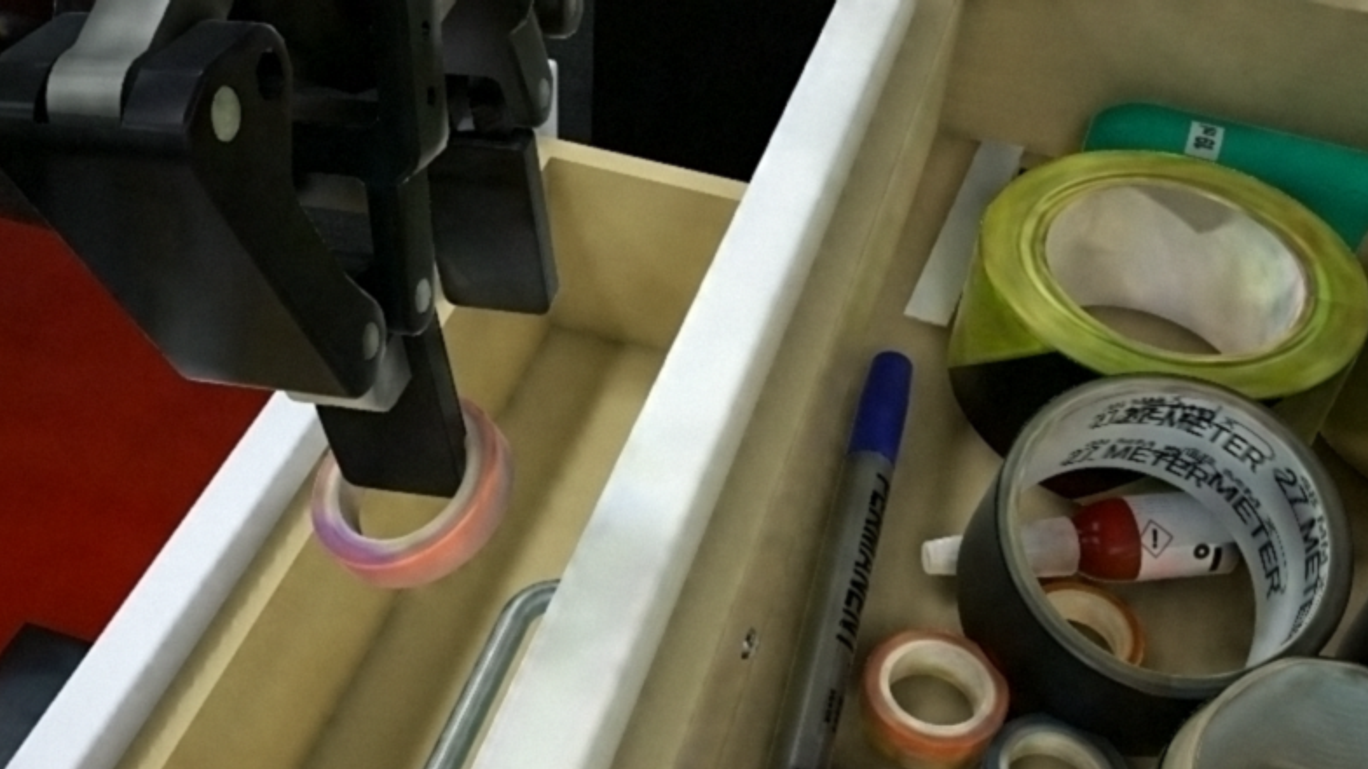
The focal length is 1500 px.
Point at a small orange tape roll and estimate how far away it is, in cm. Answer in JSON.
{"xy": [976, 668], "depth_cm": 39.0}
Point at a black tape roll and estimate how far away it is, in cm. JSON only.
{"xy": [1239, 442], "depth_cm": 38.7}
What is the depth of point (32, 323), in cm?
153.2
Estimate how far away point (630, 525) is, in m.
0.30
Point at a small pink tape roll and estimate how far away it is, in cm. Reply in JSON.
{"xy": [417, 551], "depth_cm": 24.2}
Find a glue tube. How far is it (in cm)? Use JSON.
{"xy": [1159, 520], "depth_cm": 41.7}
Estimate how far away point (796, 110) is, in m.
0.40
